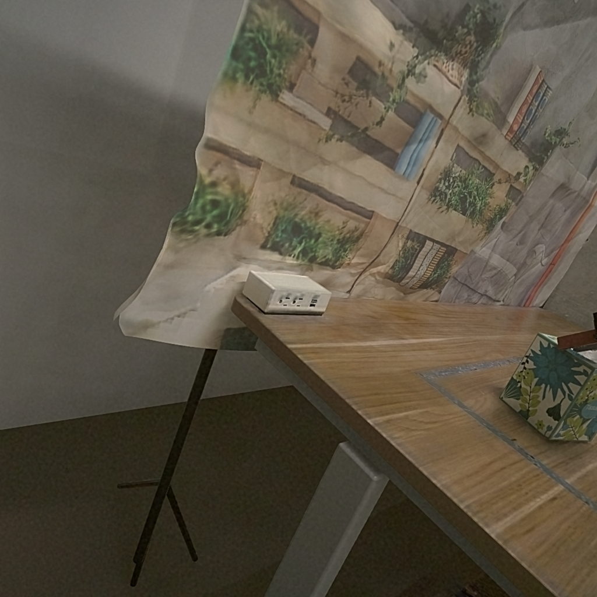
**Report the point-to-point distance between the point at (x=16, y=466) and the small white box near (x=289, y=295).**
1.11 m

**Report the point-to-point distance between the point at (x=83, y=0) and the point at (x=493, y=360).**
1.23 m

**Report the point-to-point distance between the point at (x=375, y=456) and the point at (x=580, y=239).**
1.47 m

**Report the point-to-point distance between the point at (x=101, y=285) and the point at (x=255, y=392).**
0.96 m

**Judging by depth only, is the small white box near (x=289, y=295) nearer to the viewer than the point at (x=16, y=466)?**
Yes

**For this image, is the camera closer to the point at (x=375, y=456) or not, when compared with the point at (x=101, y=285)?**
Yes

